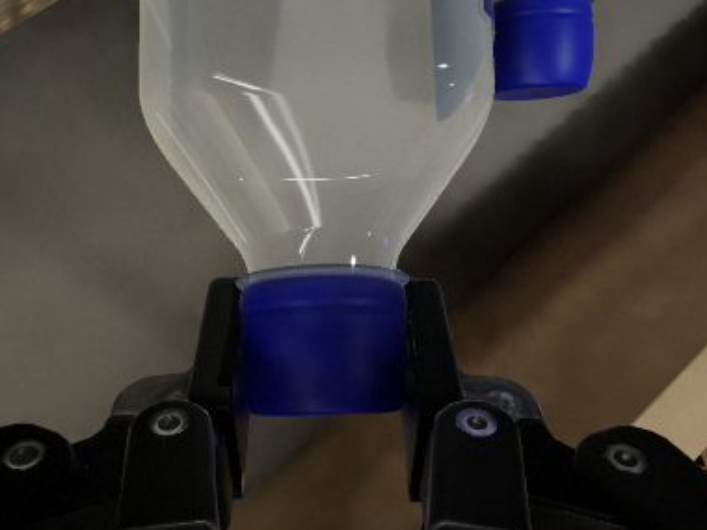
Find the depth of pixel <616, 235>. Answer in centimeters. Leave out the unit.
21.5

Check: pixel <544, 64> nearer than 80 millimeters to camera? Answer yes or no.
no

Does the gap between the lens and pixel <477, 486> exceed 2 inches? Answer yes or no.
yes

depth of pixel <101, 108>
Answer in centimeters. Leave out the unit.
18.7

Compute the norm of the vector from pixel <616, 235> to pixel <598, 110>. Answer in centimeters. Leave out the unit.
5.8

